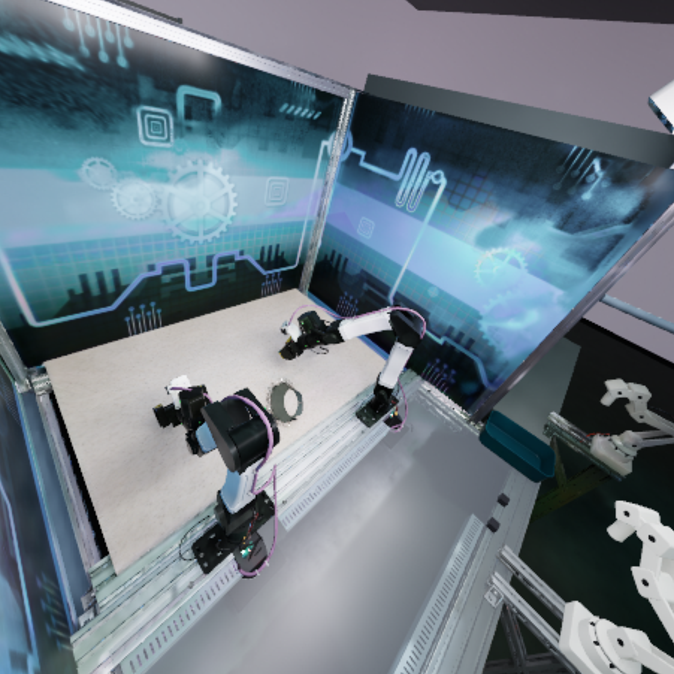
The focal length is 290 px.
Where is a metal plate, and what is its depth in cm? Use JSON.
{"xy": [280, 413], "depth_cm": 99.4}
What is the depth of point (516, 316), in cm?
98.1
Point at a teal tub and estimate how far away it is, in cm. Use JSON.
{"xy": [538, 467], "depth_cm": 106.8}
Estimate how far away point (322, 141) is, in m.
1.219
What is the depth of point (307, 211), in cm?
139.0
